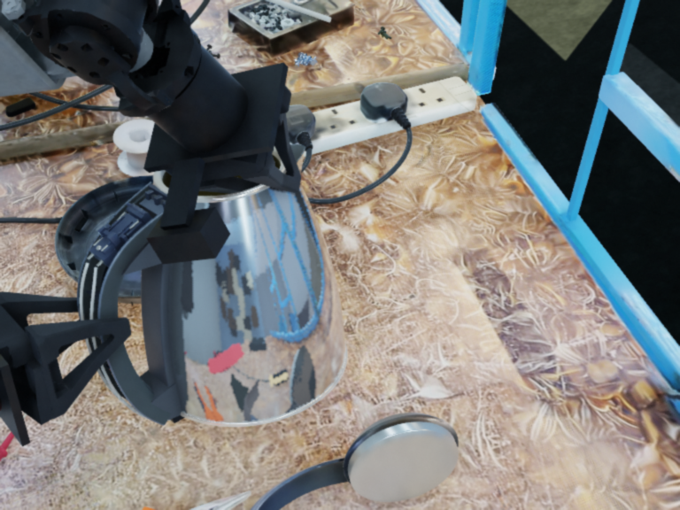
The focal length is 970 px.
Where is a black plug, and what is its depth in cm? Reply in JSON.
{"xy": [390, 108], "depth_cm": 106.7}
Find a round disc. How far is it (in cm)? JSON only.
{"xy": [419, 458], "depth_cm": 75.1}
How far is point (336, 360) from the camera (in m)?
0.785
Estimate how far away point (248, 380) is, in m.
0.735
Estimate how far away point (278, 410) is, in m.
0.756
